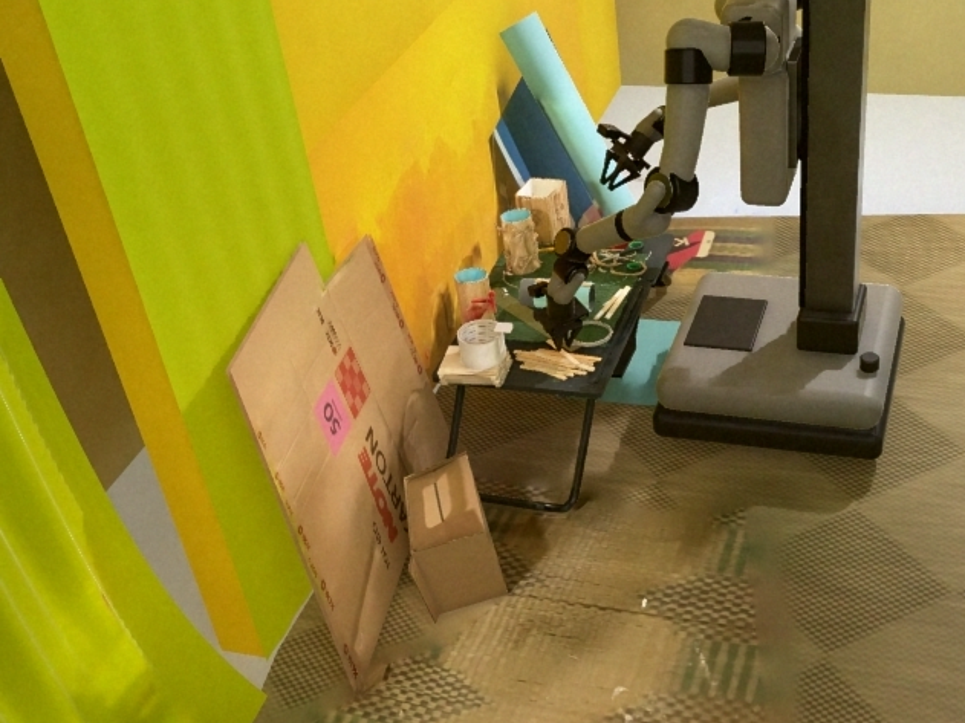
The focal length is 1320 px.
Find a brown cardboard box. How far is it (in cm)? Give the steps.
Pixel: (451, 578)
Edge pixels: (424, 469), (465, 606)
Size in pixels = sqrt((465 - 424)**2 + (606 - 469)**2) = 143 px
True size ~ 29.1 cm
Distance = focal length * true size / size in pixels = 1320 * 29.1 / 143 = 268.6 cm
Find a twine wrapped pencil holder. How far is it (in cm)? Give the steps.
Pixel: (528, 256)
Edge pixels: (512, 209), (523, 273)
Size in pixels = sqrt((523 - 512)**2 + (273 - 209)**2) = 65 px
True size ~ 15.0 cm
Distance = focal length * true size / size in pixels = 1320 * 15.0 / 65 = 304.6 cm
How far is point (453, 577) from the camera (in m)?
2.509
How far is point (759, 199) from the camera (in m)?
2.608
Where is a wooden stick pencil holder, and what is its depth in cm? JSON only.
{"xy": [467, 288], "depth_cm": 284.3}
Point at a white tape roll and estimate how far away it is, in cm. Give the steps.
Pixel: (477, 333)
Edge pixels: (458, 343), (504, 343)
Size in pixels = 504 - 458 = 46 px
True size ~ 9.5 cm
Distance = focal length * true size / size in pixels = 1320 * 9.5 / 46 = 272.6 cm
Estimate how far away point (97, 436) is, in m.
2.898
